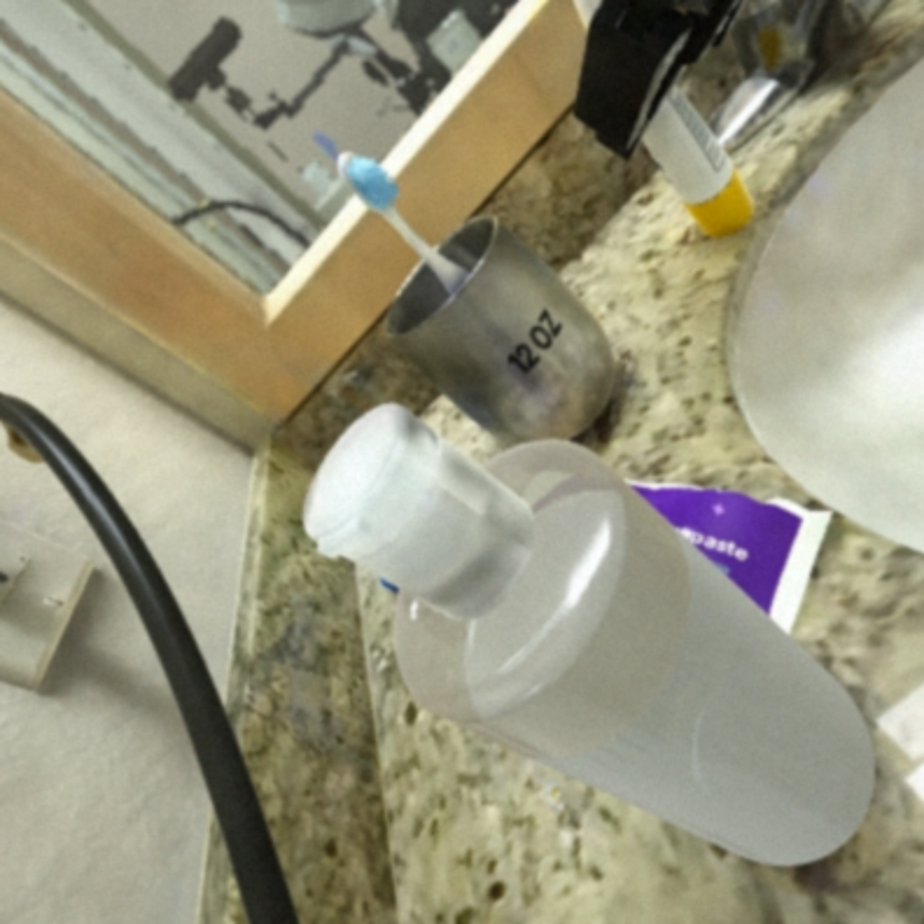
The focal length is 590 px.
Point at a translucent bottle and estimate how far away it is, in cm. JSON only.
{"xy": [752, 750], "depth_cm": 11.8}
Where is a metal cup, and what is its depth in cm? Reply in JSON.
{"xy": [514, 323], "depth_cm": 26.8}
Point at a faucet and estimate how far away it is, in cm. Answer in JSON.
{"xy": [815, 24], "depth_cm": 32.5}
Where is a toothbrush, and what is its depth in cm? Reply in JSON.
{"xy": [360, 183], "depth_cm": 20.4}
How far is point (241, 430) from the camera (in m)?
0.467
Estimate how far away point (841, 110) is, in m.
0.329
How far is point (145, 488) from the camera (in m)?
0.341
